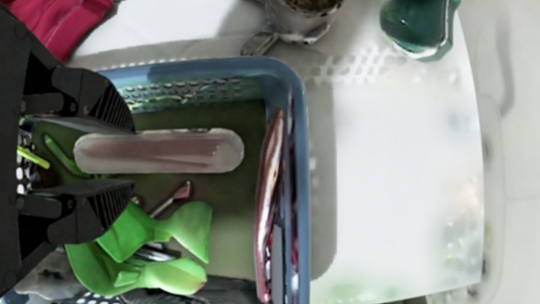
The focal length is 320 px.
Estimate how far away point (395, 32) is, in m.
0.246
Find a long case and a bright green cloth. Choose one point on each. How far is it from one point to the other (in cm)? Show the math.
Long case: pixel (227, 145), depth ≈ 23.8 cm
Bright green cloth: pixel (85, 259), depth ≈ 23.6 cm
Difference across the image ≈ 15.2 cm
Depth difference = 23.8 - 23.6 = 0.2 cm
Total distance = √(difference across the image² + depth difference²) = √(15.2² + 0.2²) = 15.2 cm
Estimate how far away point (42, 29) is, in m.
0.246
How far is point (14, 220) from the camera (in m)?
0.073
